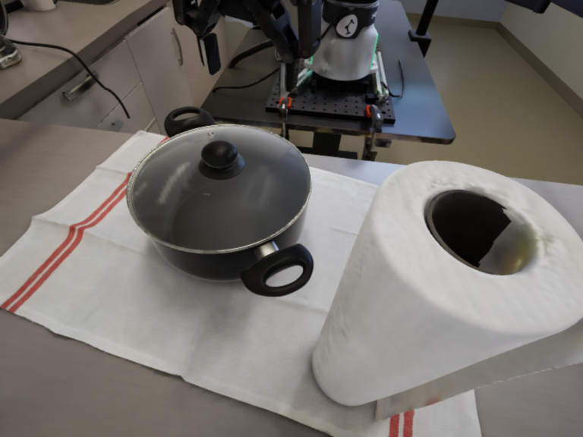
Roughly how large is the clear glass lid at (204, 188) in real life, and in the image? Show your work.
Actual span ~ 24.2 cm
Edges: (126, 188), (311, 188)
Span in pixels = 311 - 126 = 185 px
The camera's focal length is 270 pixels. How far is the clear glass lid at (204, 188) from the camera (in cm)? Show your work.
Distance from the camera = focal length * actual span / span in pixels = 270 * 24.2 / 185 = 35.3 cm
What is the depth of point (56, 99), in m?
0.803
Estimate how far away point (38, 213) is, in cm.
45.2
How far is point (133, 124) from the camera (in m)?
1.160
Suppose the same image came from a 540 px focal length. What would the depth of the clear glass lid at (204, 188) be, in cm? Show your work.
Distance from the camera = focal length * actual span / span in pixels = 540 * 24.2 / 185 = 70.6 cm
